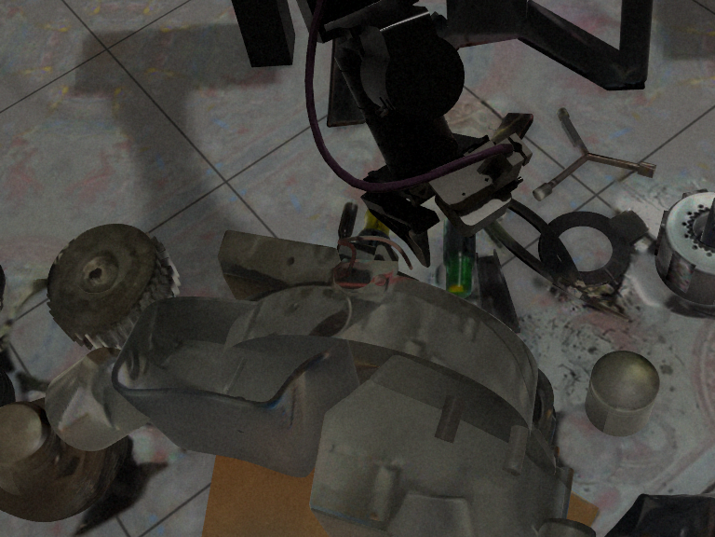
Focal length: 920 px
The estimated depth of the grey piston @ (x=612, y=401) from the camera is 797mm.
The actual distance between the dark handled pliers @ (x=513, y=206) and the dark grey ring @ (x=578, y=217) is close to 69mm.
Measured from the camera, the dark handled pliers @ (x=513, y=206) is 977mm away.
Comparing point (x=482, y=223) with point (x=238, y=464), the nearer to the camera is point (x=482, y=223).
